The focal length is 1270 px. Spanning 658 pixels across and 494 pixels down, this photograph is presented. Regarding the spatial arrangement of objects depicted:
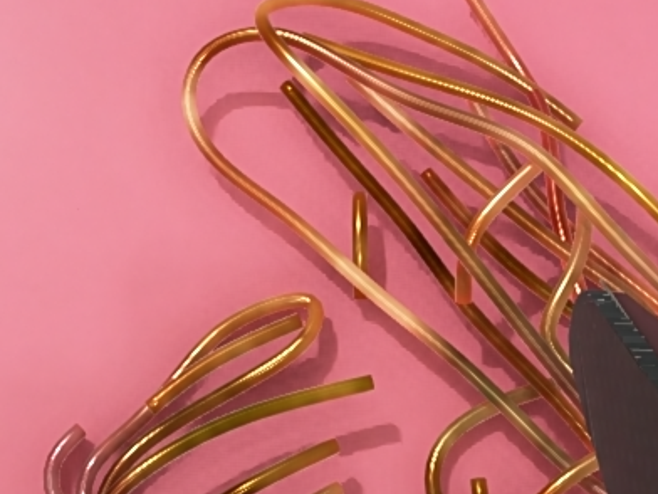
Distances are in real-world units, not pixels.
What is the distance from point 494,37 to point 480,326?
3.8 cm

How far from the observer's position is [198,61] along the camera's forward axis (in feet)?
0.489

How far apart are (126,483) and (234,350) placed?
0.018m

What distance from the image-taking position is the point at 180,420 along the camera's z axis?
0.138m

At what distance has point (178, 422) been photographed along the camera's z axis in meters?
0.138

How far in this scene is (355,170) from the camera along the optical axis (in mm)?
150

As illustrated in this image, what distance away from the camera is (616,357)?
0.321 ft

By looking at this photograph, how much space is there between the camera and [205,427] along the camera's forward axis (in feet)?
0.438

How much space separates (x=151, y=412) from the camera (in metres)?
0.137

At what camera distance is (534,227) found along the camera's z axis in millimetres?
140

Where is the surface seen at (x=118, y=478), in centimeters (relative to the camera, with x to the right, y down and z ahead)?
(-2.3, 2.5, 13.6)

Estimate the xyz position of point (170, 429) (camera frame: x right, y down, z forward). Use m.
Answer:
(-0.017, 0.020, 0.138)

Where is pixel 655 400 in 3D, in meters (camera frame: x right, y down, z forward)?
(0.022, 0.010, 0.090)

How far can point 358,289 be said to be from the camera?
14.5 cm
